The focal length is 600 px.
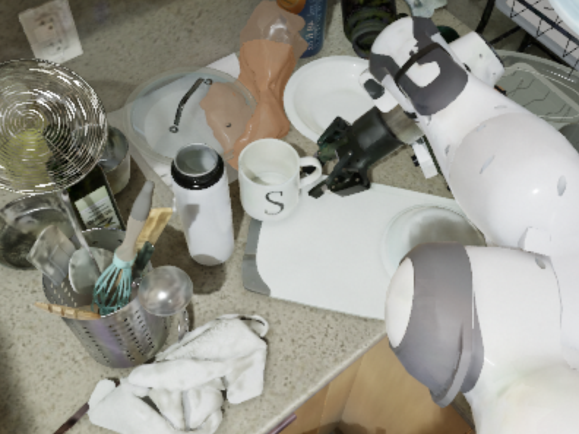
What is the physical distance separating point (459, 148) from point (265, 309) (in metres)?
0.474

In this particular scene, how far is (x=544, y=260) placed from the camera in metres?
0.431

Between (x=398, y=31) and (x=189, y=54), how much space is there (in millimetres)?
519

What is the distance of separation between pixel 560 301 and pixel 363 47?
2.835ft

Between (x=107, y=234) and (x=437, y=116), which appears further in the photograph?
(x=107, y=234)

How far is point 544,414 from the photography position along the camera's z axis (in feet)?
1.123

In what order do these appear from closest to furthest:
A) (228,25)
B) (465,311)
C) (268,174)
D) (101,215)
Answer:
1. (465,311)
2. (101,215)
3. (268,174)
4. (228,25)

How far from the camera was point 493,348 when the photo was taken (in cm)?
39.0

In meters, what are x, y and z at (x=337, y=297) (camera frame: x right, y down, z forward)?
(0.073, 0.121, 0.911)

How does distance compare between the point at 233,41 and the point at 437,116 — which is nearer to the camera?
the point at 437,116

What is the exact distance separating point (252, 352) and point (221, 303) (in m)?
0.105

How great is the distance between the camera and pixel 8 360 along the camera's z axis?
2.848 feet

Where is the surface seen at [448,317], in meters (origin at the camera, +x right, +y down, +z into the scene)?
(0.107, 0.068, 0.397)

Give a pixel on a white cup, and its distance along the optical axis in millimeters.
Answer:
[268, 173], 1013 millimeters

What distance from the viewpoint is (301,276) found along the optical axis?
0.928 metres

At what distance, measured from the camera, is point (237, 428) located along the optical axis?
2.693 ft

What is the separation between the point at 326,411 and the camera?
4.268 feet

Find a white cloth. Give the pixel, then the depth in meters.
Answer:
(193,386), 0.795 meters

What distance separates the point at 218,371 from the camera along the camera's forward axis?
81.2 centimetres
